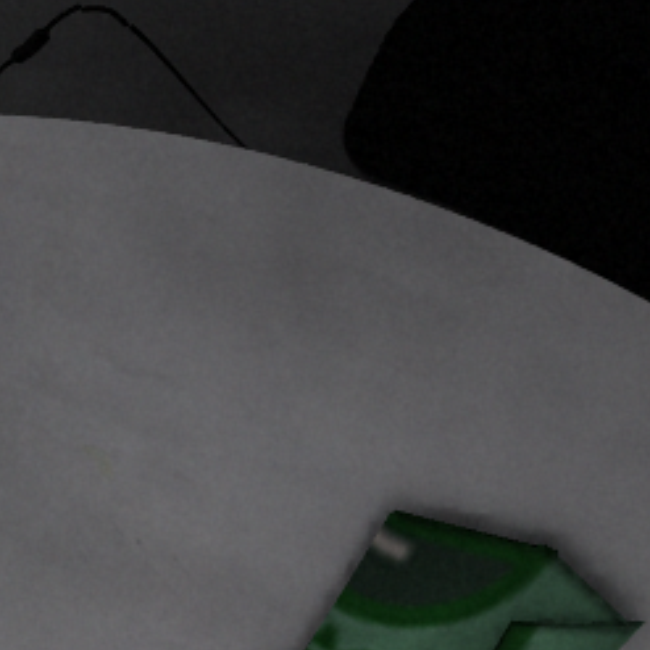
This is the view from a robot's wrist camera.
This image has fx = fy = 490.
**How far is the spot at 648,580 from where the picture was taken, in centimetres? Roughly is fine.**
20 centimetres

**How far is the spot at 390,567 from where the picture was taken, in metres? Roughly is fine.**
0.22 metres

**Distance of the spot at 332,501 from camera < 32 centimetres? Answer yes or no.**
yes

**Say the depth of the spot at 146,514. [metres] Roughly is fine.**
0.25 metres

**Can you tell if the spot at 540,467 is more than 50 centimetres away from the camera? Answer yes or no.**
no

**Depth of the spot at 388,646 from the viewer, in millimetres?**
219 millimetres

